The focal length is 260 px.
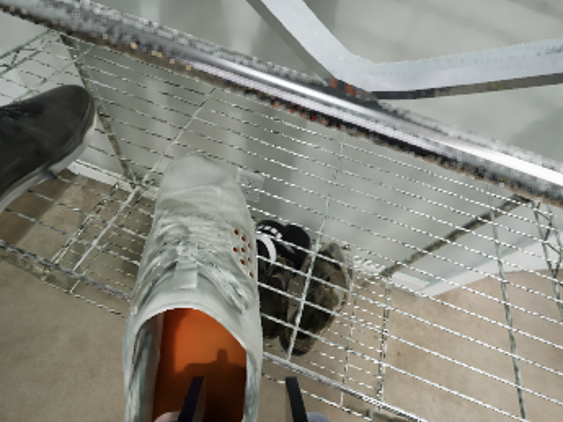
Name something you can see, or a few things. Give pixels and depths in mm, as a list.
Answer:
- metal wire shoe rack (319, 101): 28 mm

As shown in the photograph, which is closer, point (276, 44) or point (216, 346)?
point (216, 346)

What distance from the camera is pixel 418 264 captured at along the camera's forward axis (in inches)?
34.35

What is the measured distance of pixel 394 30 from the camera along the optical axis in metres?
0.40

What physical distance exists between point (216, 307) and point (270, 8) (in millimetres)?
150

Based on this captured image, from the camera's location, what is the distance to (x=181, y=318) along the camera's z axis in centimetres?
22.5

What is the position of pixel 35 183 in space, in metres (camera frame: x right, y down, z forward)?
(-0.293, -0.032, 0.274)

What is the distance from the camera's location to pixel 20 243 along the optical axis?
74.6 cm

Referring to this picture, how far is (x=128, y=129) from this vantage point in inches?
27.08

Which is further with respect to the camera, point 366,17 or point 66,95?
point 366,17

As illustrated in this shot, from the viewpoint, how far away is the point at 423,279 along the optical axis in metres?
0.94

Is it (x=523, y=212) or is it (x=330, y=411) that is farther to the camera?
(x=330, y=411)

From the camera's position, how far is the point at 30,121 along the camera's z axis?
257 millimetres

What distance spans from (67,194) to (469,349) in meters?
1.50

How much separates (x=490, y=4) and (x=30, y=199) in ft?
4.17

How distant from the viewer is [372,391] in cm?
78.3

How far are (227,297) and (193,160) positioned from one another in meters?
0.18

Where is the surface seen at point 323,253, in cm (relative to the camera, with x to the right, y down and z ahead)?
(10.3, 11.9, 73.1)
